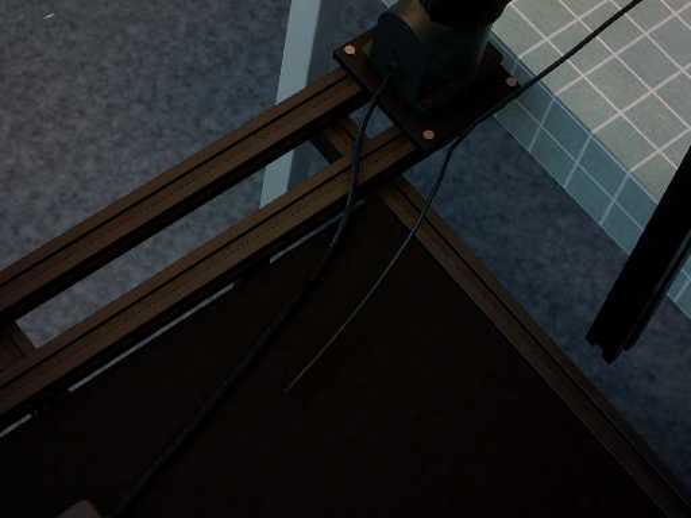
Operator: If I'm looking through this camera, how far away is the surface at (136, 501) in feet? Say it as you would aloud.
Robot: four feet
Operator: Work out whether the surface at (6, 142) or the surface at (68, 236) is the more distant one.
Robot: the surface at (6, 142)
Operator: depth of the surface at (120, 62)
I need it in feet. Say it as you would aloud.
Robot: eight feet
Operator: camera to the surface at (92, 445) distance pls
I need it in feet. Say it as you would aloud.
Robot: four feet
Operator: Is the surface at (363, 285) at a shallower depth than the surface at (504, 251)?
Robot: yes
